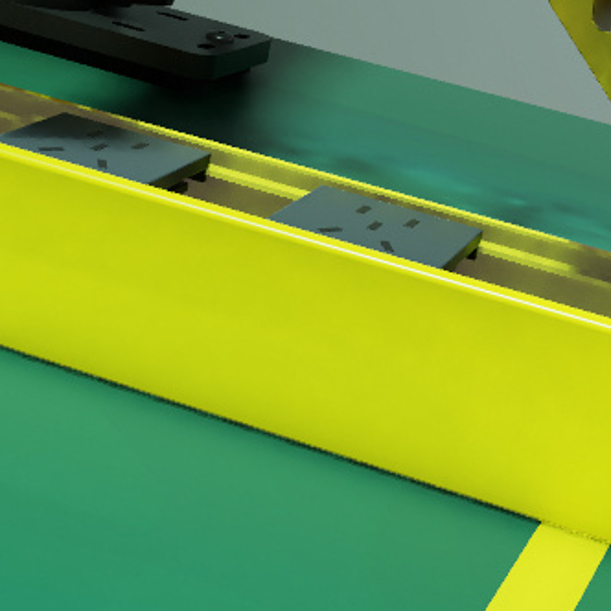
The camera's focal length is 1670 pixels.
the point at [89, 341] z distance from camera: 40.0 cm
viewer distance to the point at [553, 179]: 65.7 cm
Distance (the point at [87, 282], the point at [499, 565]): 11.9 cm
the point at [207, 100] z-depth: 67.7 cm
Distance (the point at [207, 100], the point at [553, 179]): 14.2 cm
